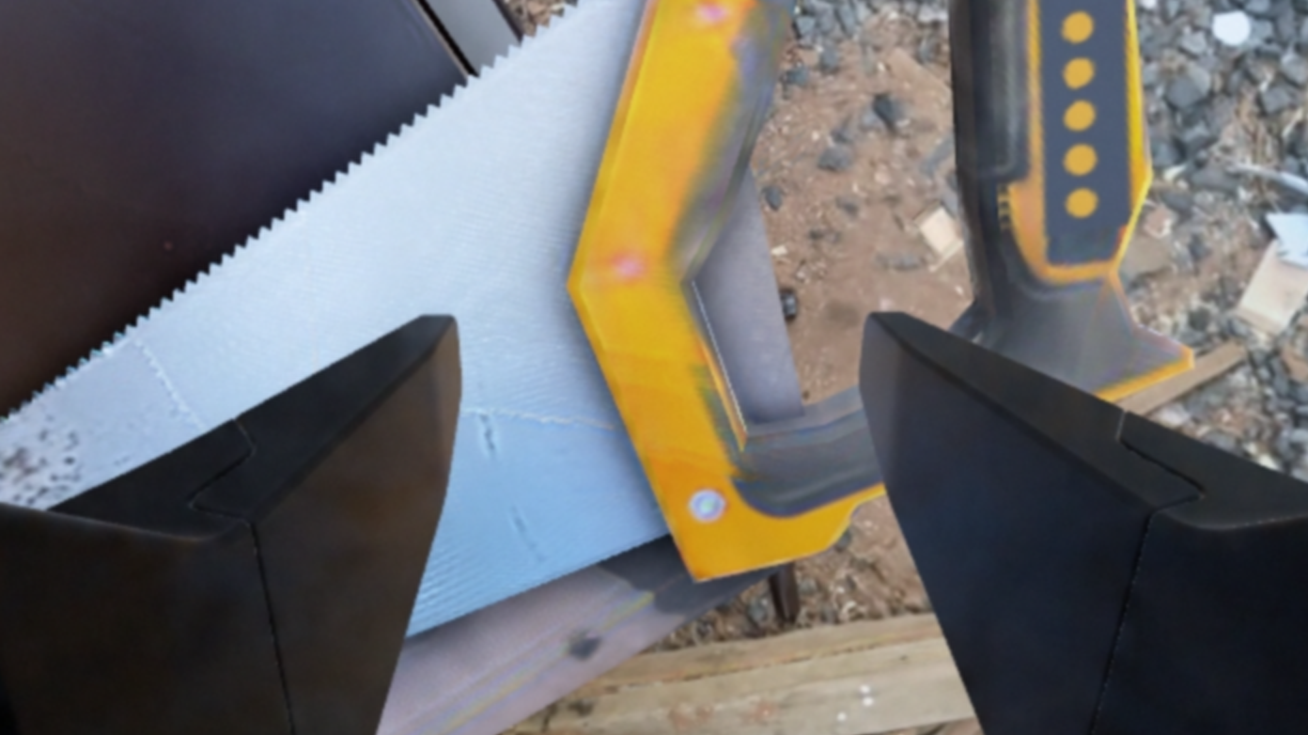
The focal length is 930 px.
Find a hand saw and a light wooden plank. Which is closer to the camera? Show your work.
Hand saw: pixel (582, 411), depth ~ 21.9 cm
Light wooden plank: pixel (920, 676), depth ~ 74.0 cm
Comparison: 21.9 < 74.0
Closer to the camera: hand saw
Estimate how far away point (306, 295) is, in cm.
21.7
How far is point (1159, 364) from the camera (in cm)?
20.0
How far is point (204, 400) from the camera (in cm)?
22.3
